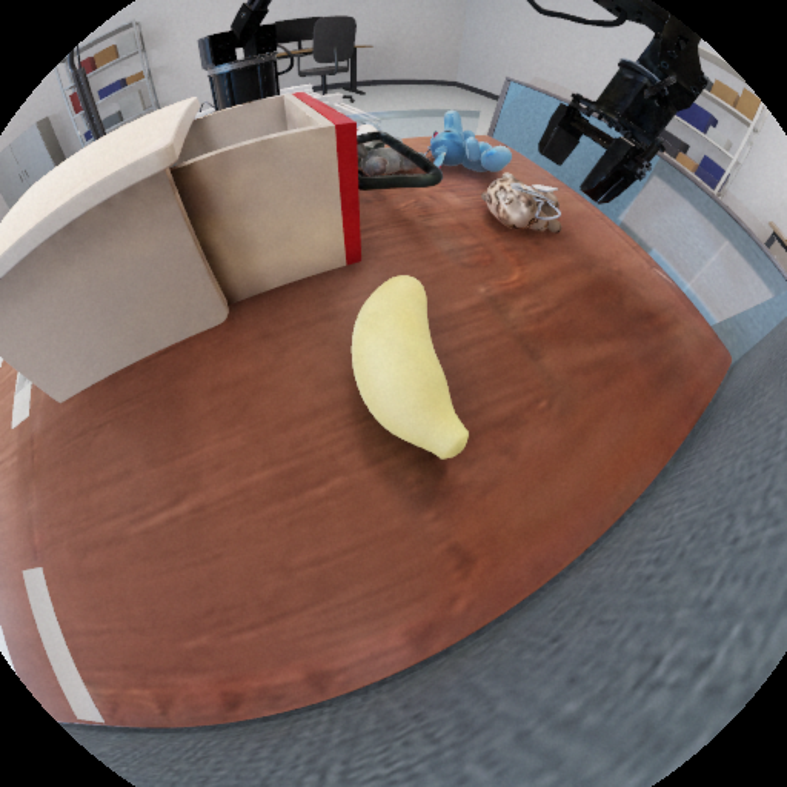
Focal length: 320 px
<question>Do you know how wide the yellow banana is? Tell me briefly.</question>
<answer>Somewhere near 31 mm.</answer>
